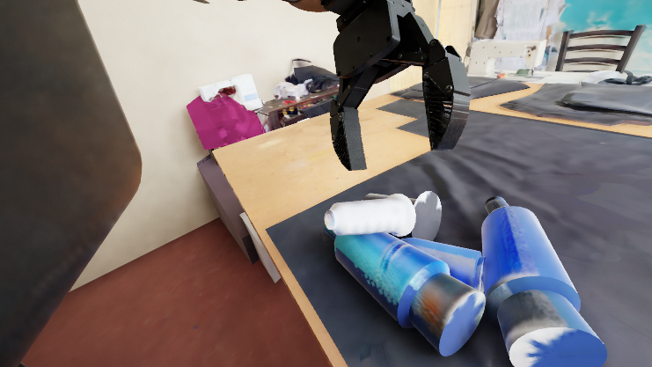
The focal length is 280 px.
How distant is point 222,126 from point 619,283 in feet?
6.046

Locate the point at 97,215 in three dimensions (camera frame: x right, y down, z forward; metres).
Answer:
(-0.090, 0.012, 0.107)

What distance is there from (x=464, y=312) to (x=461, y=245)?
0.527 feet

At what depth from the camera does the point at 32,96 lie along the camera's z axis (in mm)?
86

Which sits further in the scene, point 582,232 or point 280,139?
point 280,139

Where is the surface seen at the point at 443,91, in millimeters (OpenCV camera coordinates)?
(95, -74, 222)

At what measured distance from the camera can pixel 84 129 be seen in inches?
4.29

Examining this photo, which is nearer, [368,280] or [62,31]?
[62,31]

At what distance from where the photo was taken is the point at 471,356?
0.274 metres

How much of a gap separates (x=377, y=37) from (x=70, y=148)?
243 millimetres

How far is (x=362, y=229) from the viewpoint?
0.336 meters

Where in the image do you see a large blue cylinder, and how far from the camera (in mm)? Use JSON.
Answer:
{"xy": [535, 336], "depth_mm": 227}

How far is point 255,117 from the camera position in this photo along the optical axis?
1.853 m

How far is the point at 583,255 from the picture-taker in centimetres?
35.2

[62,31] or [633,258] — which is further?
[633,258]

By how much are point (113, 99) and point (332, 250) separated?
35.1 centimetres

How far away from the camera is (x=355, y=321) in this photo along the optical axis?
326 millimetres

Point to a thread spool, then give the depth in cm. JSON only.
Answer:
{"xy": [399, 218], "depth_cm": 35.9}

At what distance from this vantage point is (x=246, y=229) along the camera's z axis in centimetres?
165.7
